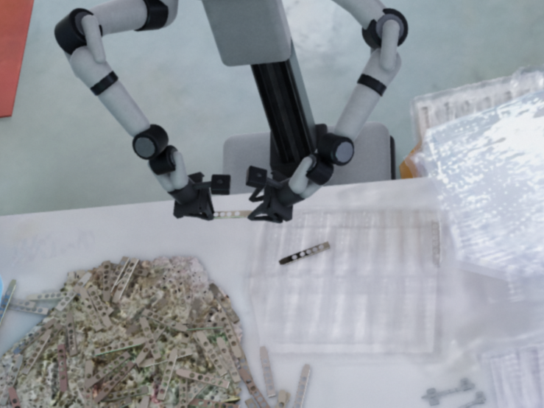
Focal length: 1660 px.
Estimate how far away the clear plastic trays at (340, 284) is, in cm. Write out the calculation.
Actual span ≈ 45.9 cm
Endpoints: (240, 284), (446, 284)
Span in the image = 446 - 240 = 206 px
Depth = focal length * actual span / span in the image = 1660 * 45.9 / 206 = 369.9 cm
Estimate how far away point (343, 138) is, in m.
3.58
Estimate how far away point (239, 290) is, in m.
3.71
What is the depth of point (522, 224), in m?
3.47
